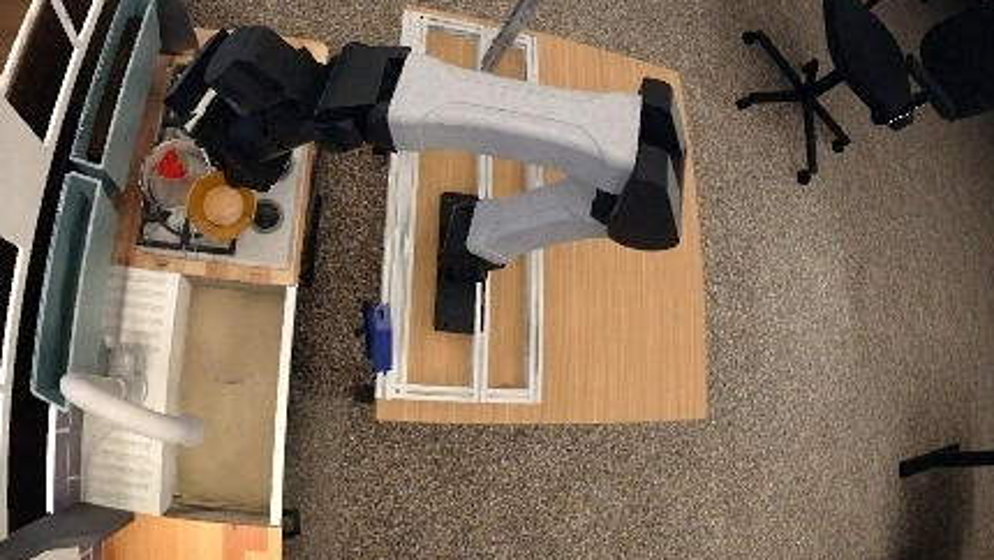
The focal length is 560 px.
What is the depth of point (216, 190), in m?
0.624
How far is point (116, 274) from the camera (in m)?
0.673
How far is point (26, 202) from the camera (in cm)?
43.8
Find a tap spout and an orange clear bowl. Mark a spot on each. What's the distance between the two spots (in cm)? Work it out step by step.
Tap spout: at (77, 389), depth ≈ 42.0 cm
Orange clear bowl: at (211, 211), depth ≈ 62.4 cm
Gap across the image ≈ 17.8 cm
Depth gap = 62.4 − 42.0 = 20.4 cm
Distance = √(gap across the image² + depth gap²) = √(17.8² + 20.4²) = 27.1 cm
